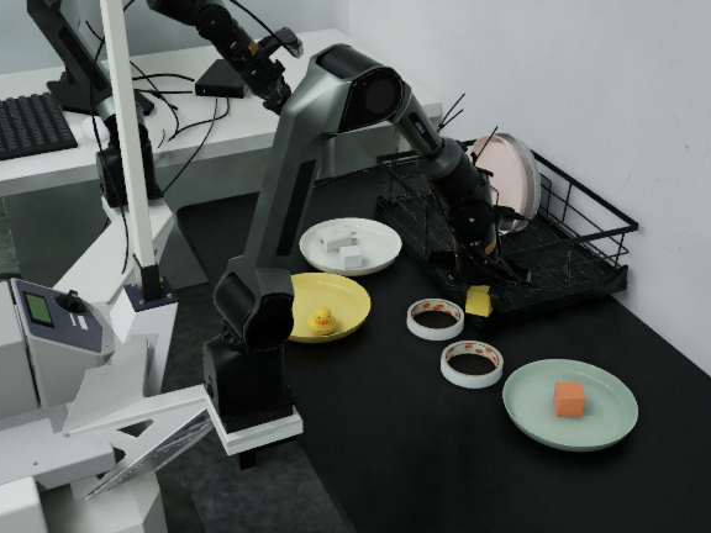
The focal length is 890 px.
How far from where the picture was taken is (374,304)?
58.57 inches

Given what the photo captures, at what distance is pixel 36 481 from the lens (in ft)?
3.729

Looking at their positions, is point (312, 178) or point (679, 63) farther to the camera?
point (679, 63)

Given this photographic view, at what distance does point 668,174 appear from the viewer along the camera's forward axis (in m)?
1.391

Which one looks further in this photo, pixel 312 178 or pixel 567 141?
pixel 567 141

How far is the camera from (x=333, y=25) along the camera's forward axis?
97.18 inches

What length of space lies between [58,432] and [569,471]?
678mm

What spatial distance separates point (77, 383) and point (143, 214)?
252mm

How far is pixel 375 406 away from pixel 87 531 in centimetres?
43.1

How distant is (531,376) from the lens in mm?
1319

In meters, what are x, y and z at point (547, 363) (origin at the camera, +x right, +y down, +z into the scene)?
(0.284, 0.143, 1.327)

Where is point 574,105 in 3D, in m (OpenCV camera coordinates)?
(0.383, -0.281, 1.567)

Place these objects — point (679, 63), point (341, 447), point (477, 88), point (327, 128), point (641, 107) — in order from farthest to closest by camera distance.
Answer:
1. point (477, 88)
2. point (641, 107)
3. point (679, 63)
4. point (341, 447)
5. point (327, 128)

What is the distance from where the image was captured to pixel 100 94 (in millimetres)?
1431

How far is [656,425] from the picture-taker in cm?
124.0

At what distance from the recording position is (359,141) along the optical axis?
2482 mm

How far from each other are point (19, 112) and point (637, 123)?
126.6 centimetres
